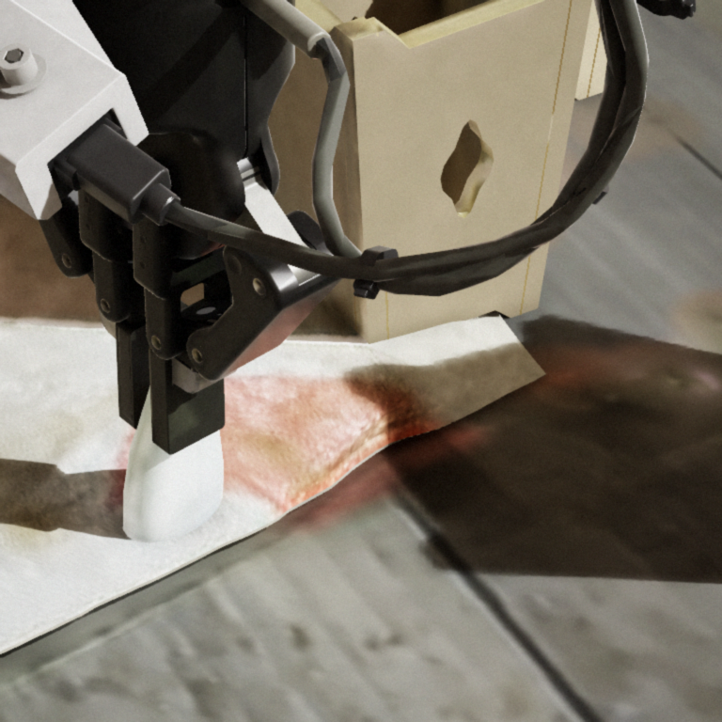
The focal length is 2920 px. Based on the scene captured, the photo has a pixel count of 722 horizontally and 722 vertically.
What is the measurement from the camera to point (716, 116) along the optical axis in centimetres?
111.1

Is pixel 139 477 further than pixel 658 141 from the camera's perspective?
No

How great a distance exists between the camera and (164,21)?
753mm

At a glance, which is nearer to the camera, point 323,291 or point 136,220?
point 136,220

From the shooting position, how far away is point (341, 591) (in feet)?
2.937

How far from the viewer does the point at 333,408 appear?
0.950 m

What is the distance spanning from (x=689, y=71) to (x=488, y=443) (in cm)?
24.5

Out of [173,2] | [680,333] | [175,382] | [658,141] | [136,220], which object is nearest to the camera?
[136,220]

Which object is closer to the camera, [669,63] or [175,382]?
[175,382]

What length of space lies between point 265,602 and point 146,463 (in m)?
0.057

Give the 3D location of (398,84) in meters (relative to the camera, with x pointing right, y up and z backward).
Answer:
(0.012, 0.086, -0.909)

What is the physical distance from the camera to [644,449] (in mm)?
951

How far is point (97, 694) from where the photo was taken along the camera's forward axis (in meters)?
0.859

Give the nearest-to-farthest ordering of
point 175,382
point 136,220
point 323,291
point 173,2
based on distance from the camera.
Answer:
point 136,220 → point 173,2 → point 323,291 → point 175,382

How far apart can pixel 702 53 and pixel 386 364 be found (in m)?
0.249

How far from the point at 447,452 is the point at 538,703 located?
117 millimetres

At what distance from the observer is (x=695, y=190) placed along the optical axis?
1071 mm

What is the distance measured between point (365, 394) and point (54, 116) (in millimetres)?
287

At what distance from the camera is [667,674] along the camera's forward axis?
0.868m

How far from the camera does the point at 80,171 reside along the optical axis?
2.253 feet

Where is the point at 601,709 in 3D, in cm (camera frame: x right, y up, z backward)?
(7.1, -10.2, -85.7)

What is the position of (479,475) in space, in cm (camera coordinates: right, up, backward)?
(3.8, -3.7, -94.0)

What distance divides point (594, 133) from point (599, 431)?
0.330 meters
